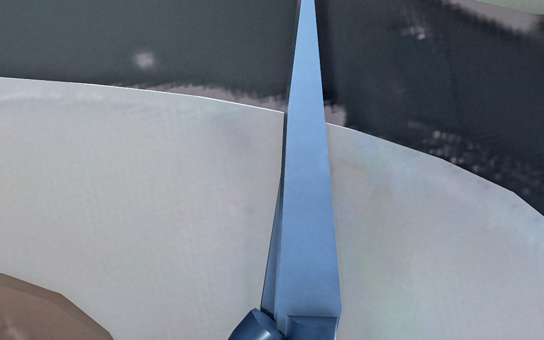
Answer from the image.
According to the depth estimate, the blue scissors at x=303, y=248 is 13.9 cm from the camera.
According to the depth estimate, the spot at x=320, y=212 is 13.8 cm from the camera.
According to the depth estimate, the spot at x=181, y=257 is 14.7 cm from the camera.
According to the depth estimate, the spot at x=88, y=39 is 16.2 cm from the camera.
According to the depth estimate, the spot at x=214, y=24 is 16.3 cm from the camera.
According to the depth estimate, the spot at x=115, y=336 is 14.9 cm from the camera.
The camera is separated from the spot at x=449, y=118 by 17.0 cm.
